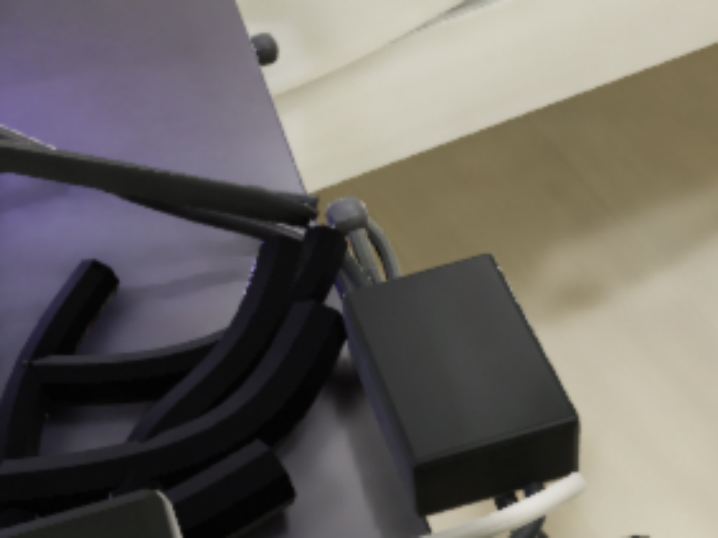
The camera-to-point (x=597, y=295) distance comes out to 1.542 m.
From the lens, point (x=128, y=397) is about 0.497 m away.
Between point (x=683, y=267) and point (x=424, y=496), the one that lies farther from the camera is point (x=683, y=267).
